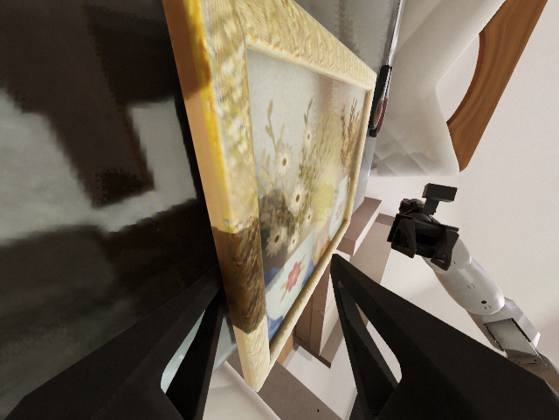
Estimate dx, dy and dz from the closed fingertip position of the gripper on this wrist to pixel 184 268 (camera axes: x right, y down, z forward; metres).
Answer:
(-0.055, 0.002, 0.000)

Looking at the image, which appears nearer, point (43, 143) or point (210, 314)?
point (43, 143)

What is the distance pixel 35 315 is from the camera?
0.223 feet

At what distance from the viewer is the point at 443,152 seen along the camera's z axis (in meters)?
0.46

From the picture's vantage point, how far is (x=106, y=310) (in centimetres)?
8.6

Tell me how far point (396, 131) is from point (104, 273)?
0.55m

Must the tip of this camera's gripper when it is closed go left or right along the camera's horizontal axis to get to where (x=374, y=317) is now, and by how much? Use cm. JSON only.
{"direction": "right", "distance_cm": 3.2}

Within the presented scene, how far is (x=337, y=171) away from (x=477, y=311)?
1.994 feet

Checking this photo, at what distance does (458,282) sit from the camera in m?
0.47

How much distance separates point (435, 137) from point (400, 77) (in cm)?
16.1

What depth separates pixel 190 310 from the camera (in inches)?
2.67

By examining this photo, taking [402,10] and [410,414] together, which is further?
[402,10]

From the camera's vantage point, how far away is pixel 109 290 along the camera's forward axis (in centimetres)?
8.4

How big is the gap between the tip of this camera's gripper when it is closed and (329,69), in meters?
0.12

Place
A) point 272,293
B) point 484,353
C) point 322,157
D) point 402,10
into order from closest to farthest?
point 484,353, point 272,293, point 322,157, point 402,10

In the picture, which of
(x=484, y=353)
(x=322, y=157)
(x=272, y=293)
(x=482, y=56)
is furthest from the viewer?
(x=482, y=56)

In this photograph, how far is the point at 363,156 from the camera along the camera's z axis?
1.154ft

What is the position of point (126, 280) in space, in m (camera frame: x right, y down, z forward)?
(-0.071, 0.033, 0.088)

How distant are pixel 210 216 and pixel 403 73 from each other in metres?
0.50

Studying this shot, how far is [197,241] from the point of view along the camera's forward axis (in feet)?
0.37

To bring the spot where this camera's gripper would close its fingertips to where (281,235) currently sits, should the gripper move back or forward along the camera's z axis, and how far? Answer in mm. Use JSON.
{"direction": "forward", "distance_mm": 19}

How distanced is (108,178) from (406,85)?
52.3cm

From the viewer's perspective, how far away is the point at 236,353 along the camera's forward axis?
0.41 m

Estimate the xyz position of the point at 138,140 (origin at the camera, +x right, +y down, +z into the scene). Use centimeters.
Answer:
(-5.7, -2.8, 7.8)

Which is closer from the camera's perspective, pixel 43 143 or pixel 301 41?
pixel 43 143

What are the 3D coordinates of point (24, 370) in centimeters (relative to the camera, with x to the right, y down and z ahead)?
(-9.3, 5.8, 6.9)

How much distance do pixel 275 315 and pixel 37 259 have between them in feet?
0.46
